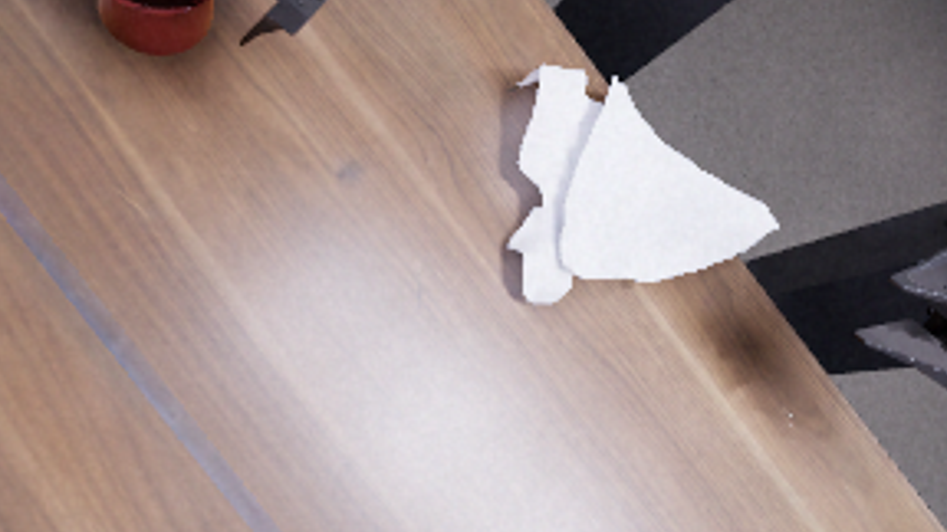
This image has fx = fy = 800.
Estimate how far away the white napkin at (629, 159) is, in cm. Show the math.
Physical size ≈ 18.1 cm
Opposite edges: (613, 78), (653, 281)
Apparent size = √((653 − 613)² + (281 − 78)²) = 207 px
Depth = focal length × physical size ÷ apparent size = 800 × 18.1 ÷ 207 = 70.0 cm
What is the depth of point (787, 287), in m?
1.097
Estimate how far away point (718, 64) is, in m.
1.994
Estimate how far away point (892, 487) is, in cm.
75.2
